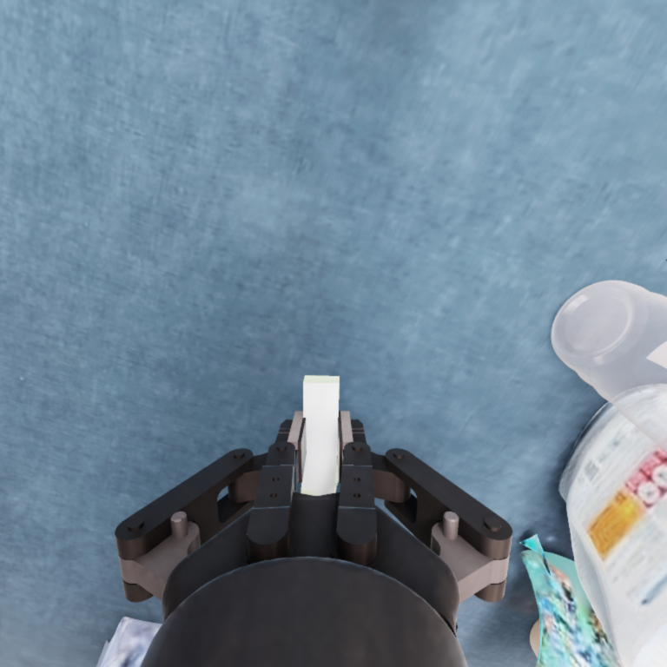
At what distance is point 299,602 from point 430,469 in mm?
95

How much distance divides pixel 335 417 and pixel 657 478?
0.176 metres

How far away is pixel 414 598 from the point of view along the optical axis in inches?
3.01

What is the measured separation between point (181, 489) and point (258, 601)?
83mm

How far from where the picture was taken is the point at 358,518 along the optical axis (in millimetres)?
113

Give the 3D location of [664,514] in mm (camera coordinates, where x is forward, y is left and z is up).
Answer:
(188, -170, -93)

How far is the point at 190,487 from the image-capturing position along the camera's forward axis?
139mm

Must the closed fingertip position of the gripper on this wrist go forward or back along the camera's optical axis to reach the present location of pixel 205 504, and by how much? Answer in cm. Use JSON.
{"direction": "back", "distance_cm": 6.7}

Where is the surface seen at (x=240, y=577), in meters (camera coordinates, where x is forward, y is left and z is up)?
(0.075, 0.019, -0.050)

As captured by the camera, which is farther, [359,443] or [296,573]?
[359,443]

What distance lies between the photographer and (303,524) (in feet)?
0.400

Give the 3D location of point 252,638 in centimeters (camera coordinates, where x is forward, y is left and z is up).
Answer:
(6.2, 1.4, -5.1)

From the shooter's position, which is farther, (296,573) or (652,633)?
(652,633)

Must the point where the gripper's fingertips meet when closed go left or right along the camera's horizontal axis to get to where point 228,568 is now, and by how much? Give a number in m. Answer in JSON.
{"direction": "left", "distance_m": 0.024}

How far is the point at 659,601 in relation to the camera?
6.93 inches

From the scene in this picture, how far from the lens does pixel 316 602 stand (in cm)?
6.7

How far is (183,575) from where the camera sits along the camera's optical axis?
0.338 feet

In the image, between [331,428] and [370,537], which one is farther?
[331,428]

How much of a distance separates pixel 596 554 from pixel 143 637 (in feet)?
1.229

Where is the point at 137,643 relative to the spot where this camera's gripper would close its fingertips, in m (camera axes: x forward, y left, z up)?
(0.121, 0.168, -0.220)

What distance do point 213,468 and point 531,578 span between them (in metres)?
0.263

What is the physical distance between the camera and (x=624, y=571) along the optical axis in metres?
0.198

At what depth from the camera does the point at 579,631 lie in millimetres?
253

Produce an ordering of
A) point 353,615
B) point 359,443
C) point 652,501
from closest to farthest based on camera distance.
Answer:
point 353,615 < point 359,443 < point 652,501

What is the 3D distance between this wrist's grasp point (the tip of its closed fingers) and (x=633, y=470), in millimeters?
179

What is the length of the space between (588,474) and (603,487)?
0.013 meters

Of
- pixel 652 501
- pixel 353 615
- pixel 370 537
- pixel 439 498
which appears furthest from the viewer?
pixel 652 501
